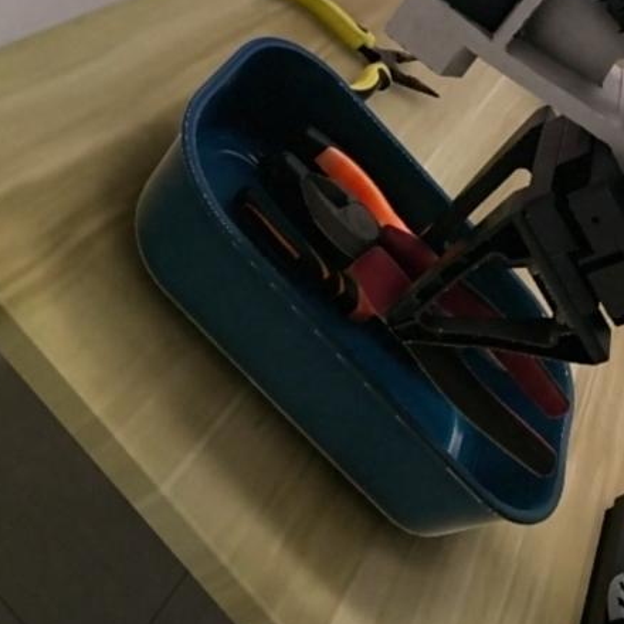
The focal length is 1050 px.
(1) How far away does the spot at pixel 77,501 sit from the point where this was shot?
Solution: 130.1 cm
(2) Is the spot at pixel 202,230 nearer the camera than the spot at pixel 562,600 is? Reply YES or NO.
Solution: YES
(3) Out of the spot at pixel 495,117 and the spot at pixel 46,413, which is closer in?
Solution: The spot at pixel 495,117
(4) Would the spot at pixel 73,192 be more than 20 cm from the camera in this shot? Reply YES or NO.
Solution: YES
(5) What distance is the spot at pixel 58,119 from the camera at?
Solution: 45.4 cm
